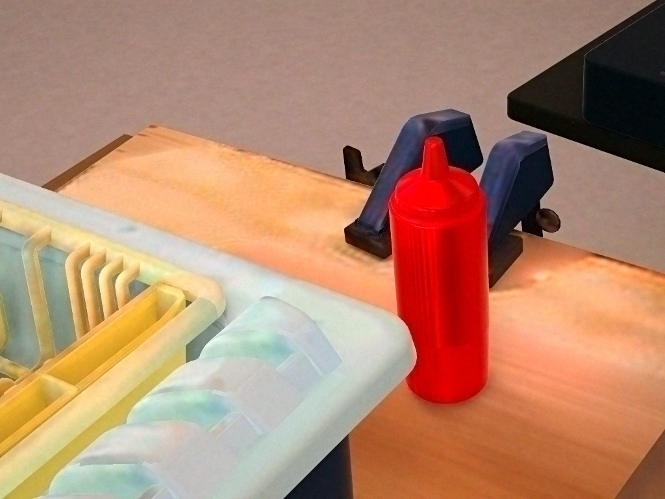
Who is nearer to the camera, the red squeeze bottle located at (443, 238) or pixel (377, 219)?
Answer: red squeeze bottle located at (443, 238)
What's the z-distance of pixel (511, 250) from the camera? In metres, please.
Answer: 0.584
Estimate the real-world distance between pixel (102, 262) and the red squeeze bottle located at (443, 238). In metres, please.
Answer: 0.118
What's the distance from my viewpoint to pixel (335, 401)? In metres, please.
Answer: 0.395
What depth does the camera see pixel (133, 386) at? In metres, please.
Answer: 0.405
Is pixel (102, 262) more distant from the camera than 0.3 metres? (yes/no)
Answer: yes
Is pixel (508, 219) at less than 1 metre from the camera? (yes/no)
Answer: yes
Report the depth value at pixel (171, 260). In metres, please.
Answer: 0.463
